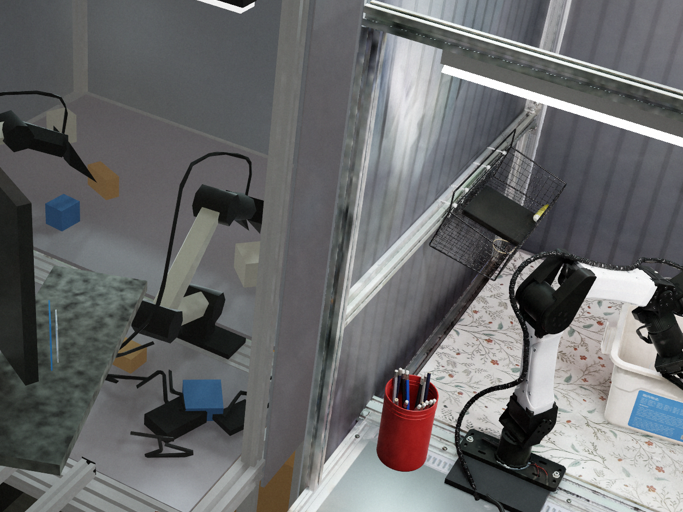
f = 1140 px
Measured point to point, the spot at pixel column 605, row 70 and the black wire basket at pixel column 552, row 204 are 3.3 ft apart.
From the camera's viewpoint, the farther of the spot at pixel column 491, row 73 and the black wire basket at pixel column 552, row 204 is the black wire basket at pixel column 552, row 204.
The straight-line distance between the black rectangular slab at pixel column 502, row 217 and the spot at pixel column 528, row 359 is 1.5 ft.
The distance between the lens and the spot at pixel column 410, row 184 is 6.8 ft.
